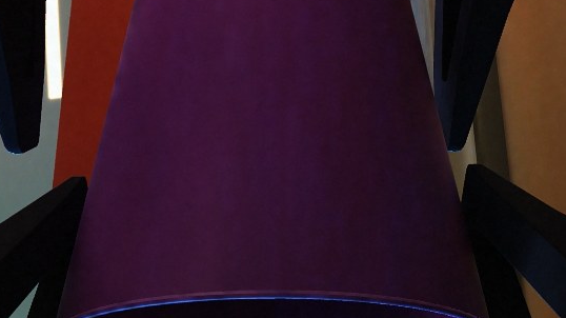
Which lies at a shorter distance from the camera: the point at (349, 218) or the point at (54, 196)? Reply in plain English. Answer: The point at (349, 218) is in front.
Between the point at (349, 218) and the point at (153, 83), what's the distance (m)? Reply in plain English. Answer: I'd say 0.043 m.
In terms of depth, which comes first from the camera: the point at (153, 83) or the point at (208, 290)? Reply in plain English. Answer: The nearer one is the point at (208, 290).
